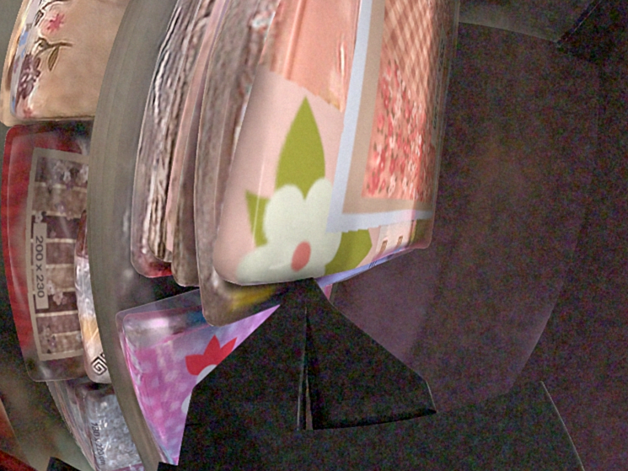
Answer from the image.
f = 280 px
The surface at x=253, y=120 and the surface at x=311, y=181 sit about 1.0 inches from each other.
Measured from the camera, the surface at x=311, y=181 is 3.3 inches away.
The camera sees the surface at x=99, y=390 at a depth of 11.0 inches.
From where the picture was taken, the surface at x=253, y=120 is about 2.7 inches away.
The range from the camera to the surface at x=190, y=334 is 6.6 inches.
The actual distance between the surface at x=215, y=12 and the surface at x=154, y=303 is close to 7.0 inches.
